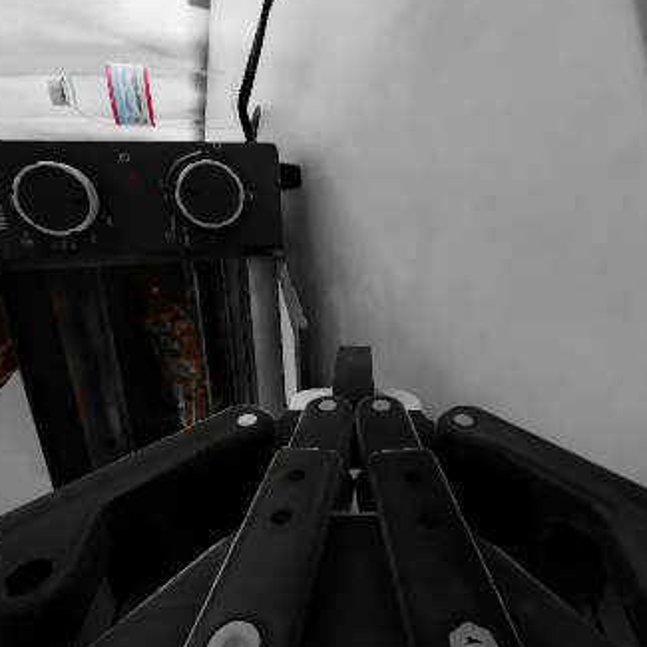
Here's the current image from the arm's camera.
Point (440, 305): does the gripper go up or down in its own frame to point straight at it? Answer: up
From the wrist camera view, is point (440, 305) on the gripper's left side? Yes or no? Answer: No
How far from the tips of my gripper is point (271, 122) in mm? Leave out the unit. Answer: 315
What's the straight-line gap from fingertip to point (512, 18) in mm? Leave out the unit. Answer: 114
